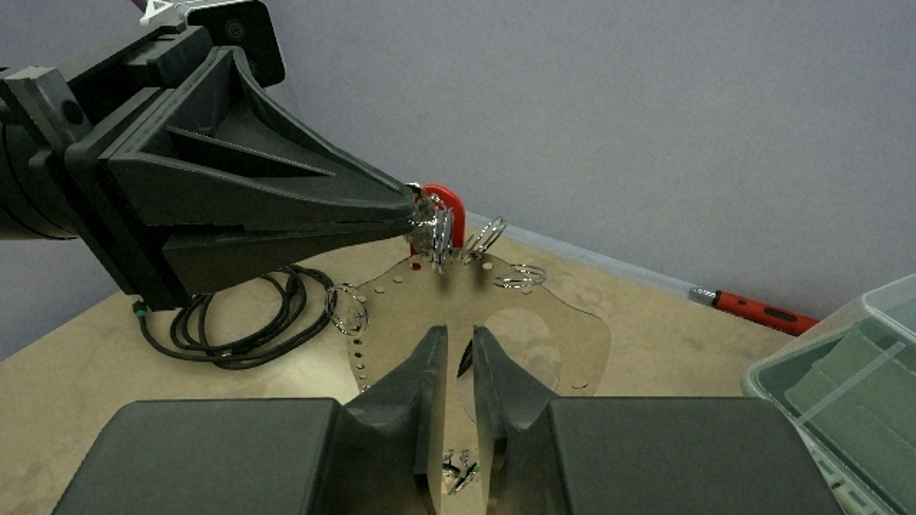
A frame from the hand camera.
Estimate the distance between the fingertips and the metal key holder plate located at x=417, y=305. Don't use digits.
Answer:
Twenty-two millimetres.
What's the along-axis gap between the gripper tips and the coiled black cable located at x=266, y=335? Don't use digits.
Answer:
One hundred seventy-eight millimetres.
gripper pushed 40 millimetres where it points... still short of the surface at x=218, y=136?
Answer:
Yep.
Estimate the left/right move needed to align the gripper with the coiled black cable located at x=266, y=335. Don't use digits.
Answer:
Left two hundred thirty millimetres.
How far is the surface at x=218, y=136 laterally from where the fingertips are? Don't use digits.
Answer:
Left ninety-one millimetres.
